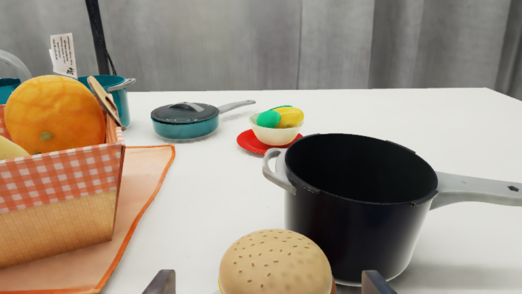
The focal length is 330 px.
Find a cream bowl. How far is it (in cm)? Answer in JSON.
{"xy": [264, 136], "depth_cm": 47.4}
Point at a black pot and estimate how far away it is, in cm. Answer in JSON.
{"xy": [379, 223], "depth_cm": 21.6}
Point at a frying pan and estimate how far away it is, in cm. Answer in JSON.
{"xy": [196, 130], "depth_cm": 52.0}
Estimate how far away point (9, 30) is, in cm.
96.2
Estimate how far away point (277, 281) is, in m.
0.18
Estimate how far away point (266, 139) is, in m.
0.48
